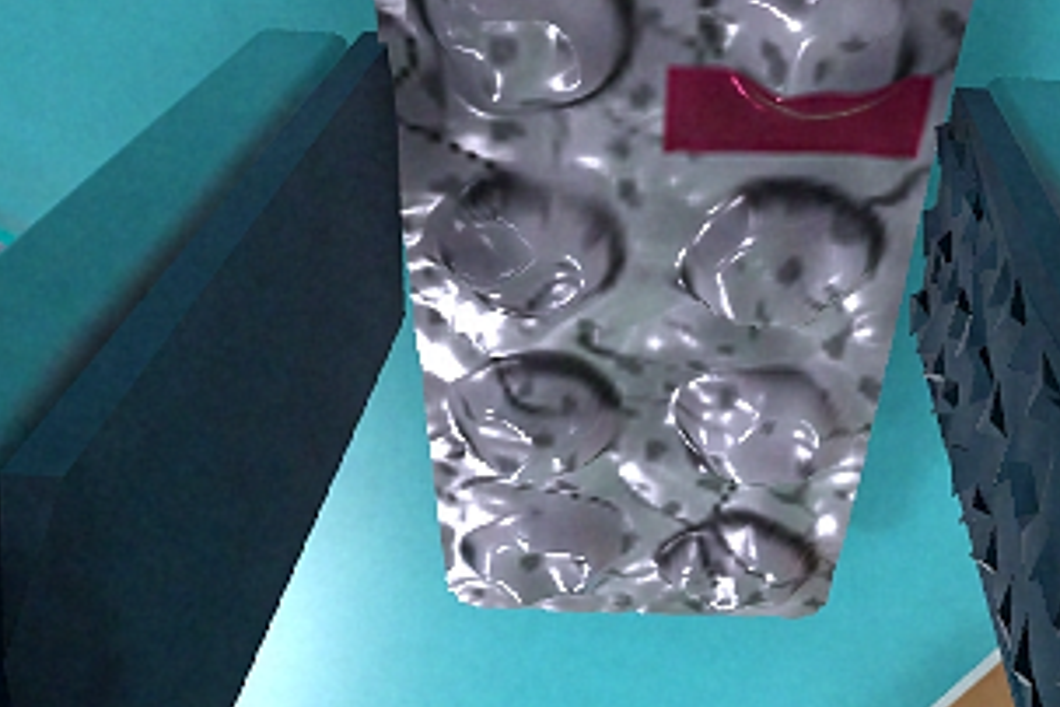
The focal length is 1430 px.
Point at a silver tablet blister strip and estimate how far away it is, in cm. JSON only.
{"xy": [603, 180], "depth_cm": 9.6}
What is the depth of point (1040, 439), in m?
0.064
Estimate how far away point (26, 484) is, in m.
0.045
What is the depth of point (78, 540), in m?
0.046
